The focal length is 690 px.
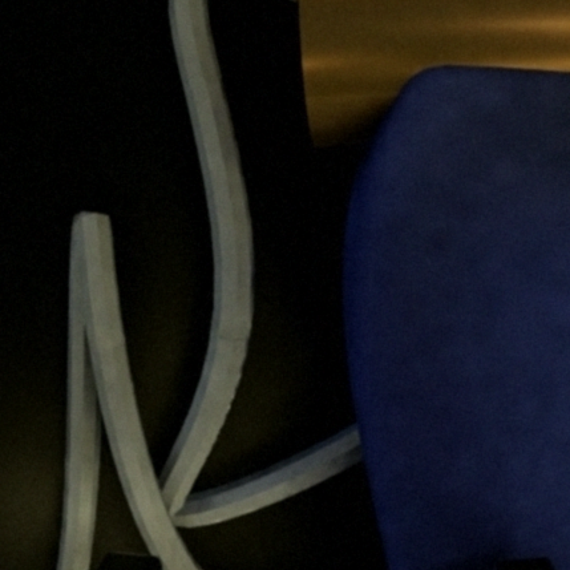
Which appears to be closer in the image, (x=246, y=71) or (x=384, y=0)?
(x=384, y=0)

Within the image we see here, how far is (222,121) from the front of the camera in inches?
3.62

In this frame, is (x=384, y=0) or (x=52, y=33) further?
(x=52, y=33)

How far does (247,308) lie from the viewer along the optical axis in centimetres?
9.4

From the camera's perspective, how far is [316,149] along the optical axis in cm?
9.7

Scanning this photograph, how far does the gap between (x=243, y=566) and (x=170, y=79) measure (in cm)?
8.1

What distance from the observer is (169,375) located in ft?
0.350

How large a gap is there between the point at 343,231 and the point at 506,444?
0.127ft

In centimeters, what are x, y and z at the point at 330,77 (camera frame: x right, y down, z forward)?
(0.5, -2.3, 7.3)

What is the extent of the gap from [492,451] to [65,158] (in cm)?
7.4

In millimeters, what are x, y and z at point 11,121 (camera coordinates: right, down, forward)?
(-44, -25, 101)

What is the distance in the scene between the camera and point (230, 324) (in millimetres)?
94

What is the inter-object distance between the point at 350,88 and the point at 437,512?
52 millimetres

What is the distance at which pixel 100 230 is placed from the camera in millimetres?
97

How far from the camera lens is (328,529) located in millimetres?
110

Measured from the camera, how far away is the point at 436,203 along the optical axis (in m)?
0.074
